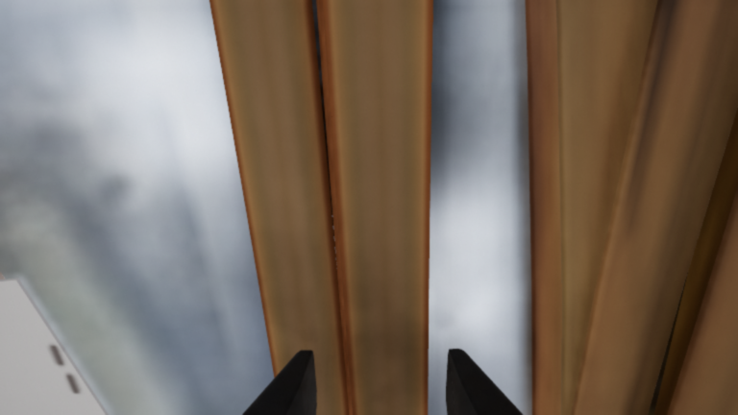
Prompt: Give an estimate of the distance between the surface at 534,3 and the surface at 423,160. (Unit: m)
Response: Approx. 0.032 meters.

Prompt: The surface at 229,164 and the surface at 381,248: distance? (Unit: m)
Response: Approx. 0.035 meters.

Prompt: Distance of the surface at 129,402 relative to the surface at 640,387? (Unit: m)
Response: Approx. 0.125 meters.

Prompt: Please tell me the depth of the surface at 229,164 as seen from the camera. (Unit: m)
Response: Approx. 0.107 meters.

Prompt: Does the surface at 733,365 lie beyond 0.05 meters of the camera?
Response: Yes.

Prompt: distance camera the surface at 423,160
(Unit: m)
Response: Approx. 0.096 meters.

